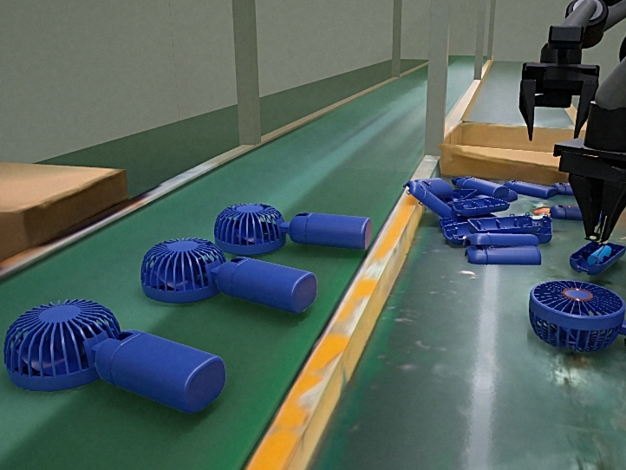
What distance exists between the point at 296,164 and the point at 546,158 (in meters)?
0.46

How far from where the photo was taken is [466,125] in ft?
4.79

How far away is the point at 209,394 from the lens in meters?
0.44

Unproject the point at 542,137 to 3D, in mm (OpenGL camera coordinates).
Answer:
(518, 221, -1386)

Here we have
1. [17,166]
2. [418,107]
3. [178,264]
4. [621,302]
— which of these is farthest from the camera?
[418,107]

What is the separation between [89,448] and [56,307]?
136 millimetres

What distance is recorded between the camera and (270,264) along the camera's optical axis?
592 mm

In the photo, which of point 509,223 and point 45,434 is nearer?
point 45,434

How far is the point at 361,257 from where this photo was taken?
721mm

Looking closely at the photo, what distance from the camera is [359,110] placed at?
1.88 m

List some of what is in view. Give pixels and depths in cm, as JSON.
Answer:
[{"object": "blue handheld fan", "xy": [162, 365], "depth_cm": 43.1}, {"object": "blue handle cover", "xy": [492, 240], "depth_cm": 78.3}]

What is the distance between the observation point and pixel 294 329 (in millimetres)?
561

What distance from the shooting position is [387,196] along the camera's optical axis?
3.134 feet

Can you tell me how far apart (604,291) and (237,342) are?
35.0 centimetres

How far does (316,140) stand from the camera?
1.40 m

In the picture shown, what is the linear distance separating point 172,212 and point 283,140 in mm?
550

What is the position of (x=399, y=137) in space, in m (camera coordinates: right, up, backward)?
(0.199, 0.224, -1.435)

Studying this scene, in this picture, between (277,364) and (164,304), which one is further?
(164,304)
